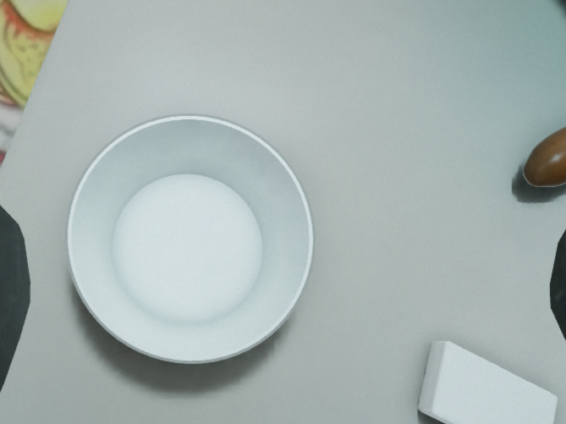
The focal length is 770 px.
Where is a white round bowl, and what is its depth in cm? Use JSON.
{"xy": [173, 272], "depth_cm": 42.6}
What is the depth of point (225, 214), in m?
0.436
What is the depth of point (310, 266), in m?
0.380
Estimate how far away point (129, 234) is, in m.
0.429
